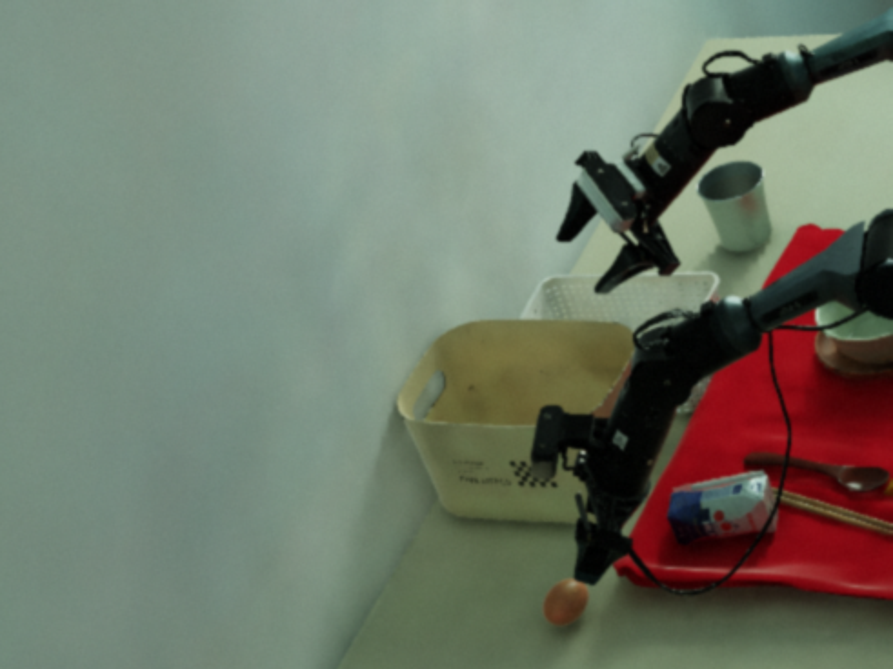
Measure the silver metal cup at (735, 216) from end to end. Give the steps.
Physical size ≈ 10.1 cm
Endpoints: (727, 163), (741, 250)
Size in the image = √((741 - 727)² + (250 - 163)²) = 88 px
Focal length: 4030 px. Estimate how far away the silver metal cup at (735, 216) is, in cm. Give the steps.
Depth = focal length × physical size / size in the image = 4030 × 10.1 / 88 = 462.5 cm
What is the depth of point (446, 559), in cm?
424.0
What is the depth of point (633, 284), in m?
4.404
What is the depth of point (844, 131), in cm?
466.5
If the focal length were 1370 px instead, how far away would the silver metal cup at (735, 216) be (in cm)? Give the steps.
Depth = focal length × physical size / size in the image = 1370 × 10.1 / 88 = 157.2 cm
